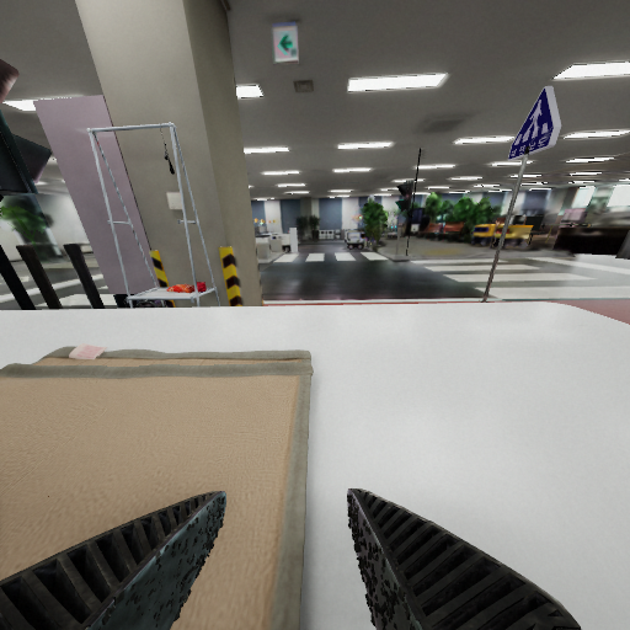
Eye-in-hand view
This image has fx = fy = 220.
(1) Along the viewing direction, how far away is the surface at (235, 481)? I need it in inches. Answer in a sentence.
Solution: The camera sees the surface at (235, 481) at a depth of 5.0 inches.
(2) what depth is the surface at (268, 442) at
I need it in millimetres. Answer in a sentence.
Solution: Relative to the camera, the surface at (268, 442) sits at a depth of 148 millimetres.
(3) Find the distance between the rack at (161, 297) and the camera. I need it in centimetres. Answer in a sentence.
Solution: The camera sees the rack at (161, 297) at a depth of 164.5 centimetres.
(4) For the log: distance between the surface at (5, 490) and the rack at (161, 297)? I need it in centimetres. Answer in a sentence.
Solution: distance from the surface at (5, 490) to the rack at (161, 297) is roughly 182.5 centimetres
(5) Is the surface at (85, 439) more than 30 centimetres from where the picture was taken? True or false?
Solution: false
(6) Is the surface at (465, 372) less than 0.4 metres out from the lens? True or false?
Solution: true
